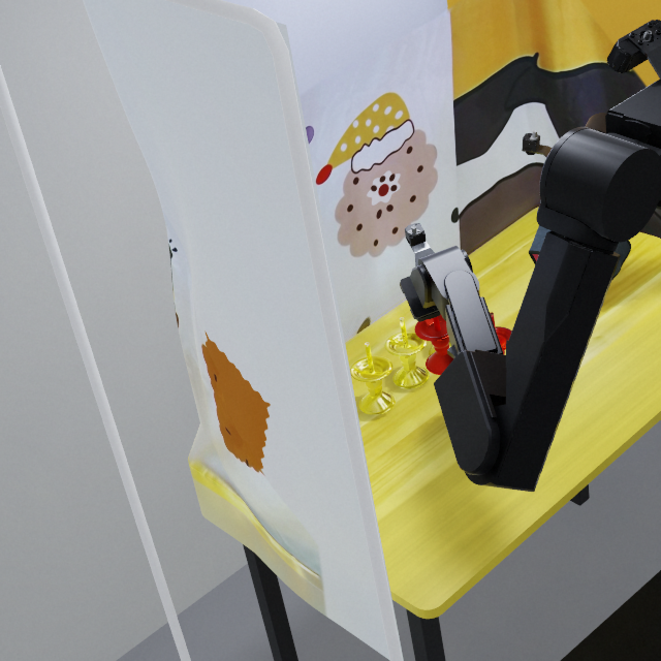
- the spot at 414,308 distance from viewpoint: 202 cm.
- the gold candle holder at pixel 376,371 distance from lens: 227 cm.
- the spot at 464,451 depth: 174 cm.
